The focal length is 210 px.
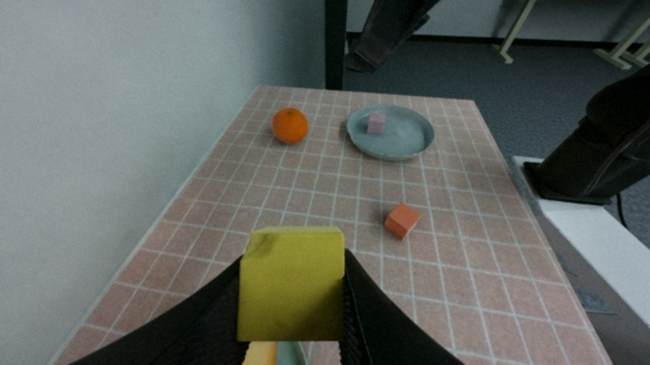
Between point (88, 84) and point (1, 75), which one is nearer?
point (1, 75)

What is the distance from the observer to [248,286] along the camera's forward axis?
0.07 m

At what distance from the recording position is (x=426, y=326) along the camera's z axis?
247 mm

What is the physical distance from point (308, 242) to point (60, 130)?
31.4 cm

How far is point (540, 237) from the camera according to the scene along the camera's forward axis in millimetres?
316

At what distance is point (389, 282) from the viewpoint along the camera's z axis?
27.8 centimetres

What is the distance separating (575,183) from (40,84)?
655 millimetres

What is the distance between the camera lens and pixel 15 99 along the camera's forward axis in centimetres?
18.8

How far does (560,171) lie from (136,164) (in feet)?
2.04

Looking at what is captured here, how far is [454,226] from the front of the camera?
0.33 m

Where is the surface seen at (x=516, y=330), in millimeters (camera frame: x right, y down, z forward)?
(219, 170, 244)

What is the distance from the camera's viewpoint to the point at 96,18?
237mm

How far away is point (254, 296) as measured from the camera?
68 millimetres

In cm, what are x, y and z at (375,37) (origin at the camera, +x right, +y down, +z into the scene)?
(3.5, -10.1, 14.8)

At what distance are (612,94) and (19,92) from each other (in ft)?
2.11

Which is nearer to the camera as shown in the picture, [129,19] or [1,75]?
[1,75]

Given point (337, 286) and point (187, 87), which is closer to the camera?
point (337, 286)
